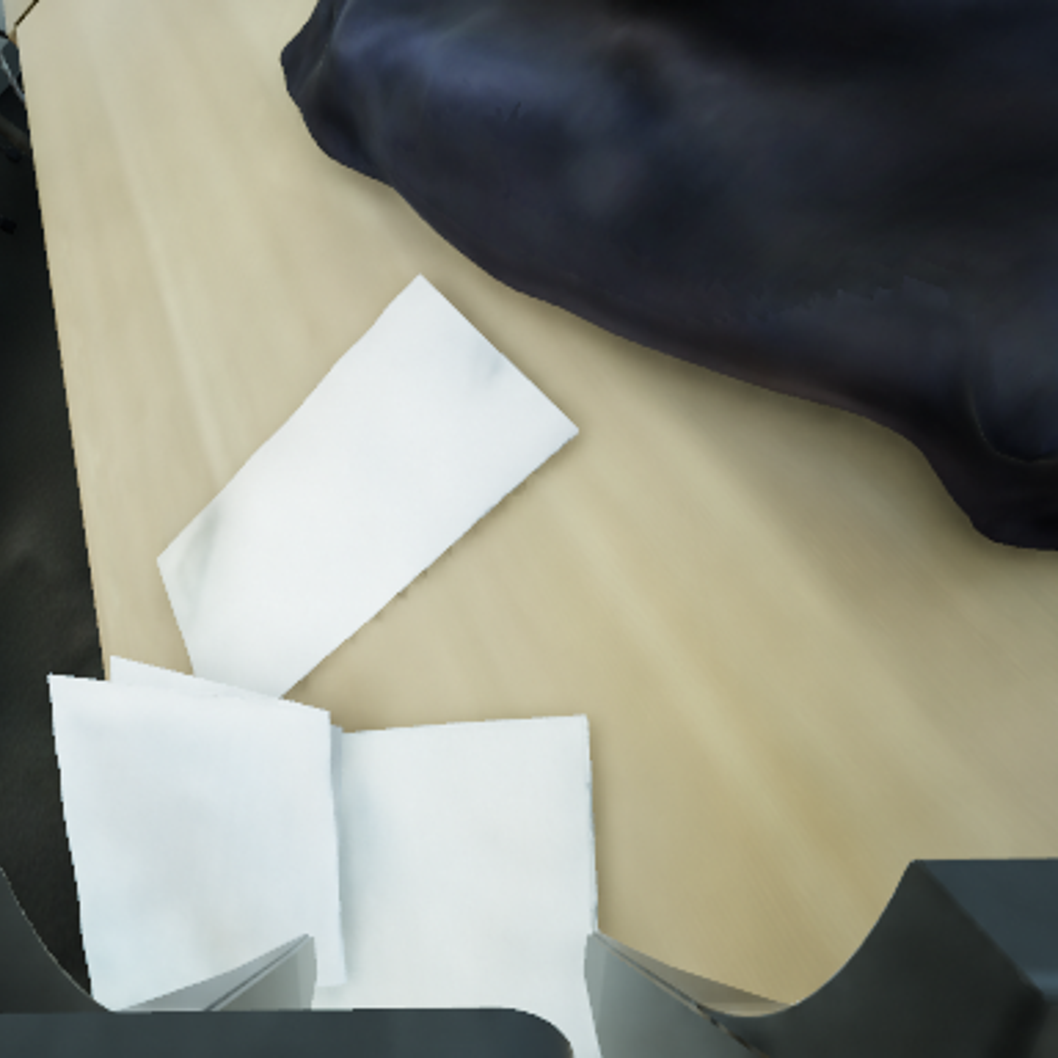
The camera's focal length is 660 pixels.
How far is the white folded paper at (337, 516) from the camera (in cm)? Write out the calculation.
Real size ≈ 19.3 cm
Endpoints: (192, 665), (498, 352)
Apparent size = √((498 − 192)² + (665 − 352)²) = 438 px
Depth = focal length × real size ÷ apparent size = 660 × 19.3 ÷ 438 = 29.1 cm
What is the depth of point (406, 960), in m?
0.207
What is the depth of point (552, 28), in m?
0.241
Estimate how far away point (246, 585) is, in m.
0.297
